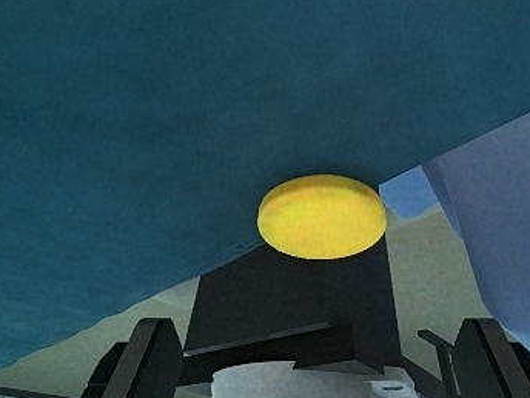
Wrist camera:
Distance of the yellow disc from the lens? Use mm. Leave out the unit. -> 135
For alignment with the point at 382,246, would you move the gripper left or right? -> right
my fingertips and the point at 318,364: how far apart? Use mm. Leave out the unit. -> 154
